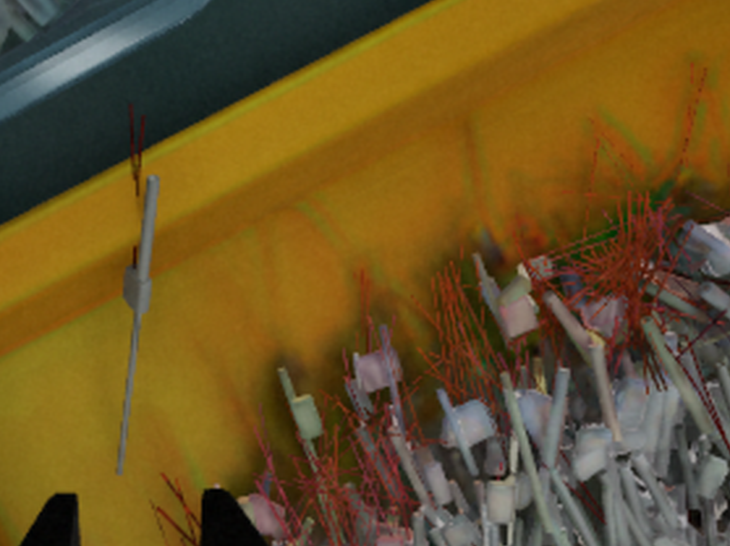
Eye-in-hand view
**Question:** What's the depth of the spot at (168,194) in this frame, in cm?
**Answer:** 14.3 cm.

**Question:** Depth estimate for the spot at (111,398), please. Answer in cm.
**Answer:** 17.6 cm.

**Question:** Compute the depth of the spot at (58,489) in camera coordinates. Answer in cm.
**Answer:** 17.5 cm.

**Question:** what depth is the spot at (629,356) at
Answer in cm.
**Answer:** 19.1 cm.

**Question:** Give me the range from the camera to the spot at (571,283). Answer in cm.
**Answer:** 18.9 cm.

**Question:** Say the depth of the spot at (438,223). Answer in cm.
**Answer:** 19.3 cm.

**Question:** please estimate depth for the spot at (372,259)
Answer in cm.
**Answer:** 18.9 cm.

